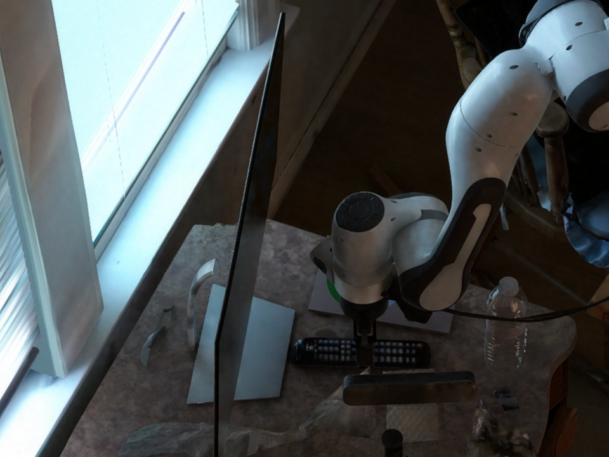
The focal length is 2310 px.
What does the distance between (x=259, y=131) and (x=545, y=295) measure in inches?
47.27

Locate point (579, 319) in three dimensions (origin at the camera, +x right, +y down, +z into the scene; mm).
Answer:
(516, 171, 4337)

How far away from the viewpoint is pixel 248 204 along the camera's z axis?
3.269 metres

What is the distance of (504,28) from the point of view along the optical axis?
3884 mm

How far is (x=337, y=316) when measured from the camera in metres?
3.677

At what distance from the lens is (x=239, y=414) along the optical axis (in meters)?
3.566

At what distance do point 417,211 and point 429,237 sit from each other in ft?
0.157

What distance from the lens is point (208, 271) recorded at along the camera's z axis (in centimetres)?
347.5

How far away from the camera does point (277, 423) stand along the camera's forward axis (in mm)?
3554

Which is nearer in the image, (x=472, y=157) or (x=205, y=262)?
(x=472, y=157)

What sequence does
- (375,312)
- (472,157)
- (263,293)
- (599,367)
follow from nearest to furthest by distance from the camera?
1. (472,157)
2. (375,312)
3. (263,293)
4. (599,367)

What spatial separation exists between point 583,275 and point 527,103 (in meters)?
1.316

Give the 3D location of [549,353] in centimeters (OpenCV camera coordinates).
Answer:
(38.4, 19.5, 362.2)

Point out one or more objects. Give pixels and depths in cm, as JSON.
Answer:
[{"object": "black remote control", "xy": [339, 353], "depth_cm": 360.1}, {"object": "thin dark screen", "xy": [233, 353], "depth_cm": 332.9}]

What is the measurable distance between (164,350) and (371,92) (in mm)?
1211

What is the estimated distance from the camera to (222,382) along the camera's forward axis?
3214mm

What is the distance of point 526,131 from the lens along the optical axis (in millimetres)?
3173

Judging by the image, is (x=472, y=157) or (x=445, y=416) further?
(x=445, y=416)
